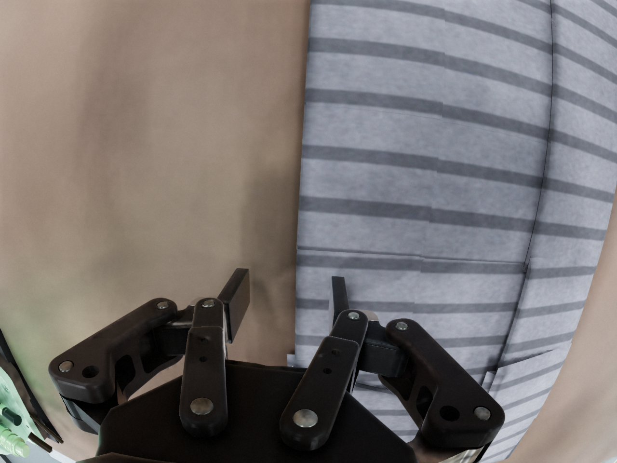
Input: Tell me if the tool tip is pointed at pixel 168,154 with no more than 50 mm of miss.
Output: No
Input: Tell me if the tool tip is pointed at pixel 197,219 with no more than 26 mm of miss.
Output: No
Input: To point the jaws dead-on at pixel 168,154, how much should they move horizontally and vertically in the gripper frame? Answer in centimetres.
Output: 6.7 cm to the left, 7.2 cm up
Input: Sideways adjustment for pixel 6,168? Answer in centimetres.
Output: 23.4 cm to the left
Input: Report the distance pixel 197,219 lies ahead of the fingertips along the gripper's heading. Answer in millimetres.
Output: Approx. 9 mm
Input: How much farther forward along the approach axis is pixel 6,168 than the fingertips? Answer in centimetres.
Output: Approx. 1.0 cm
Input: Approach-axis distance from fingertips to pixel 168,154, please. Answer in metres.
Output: Approx. 0.009 m
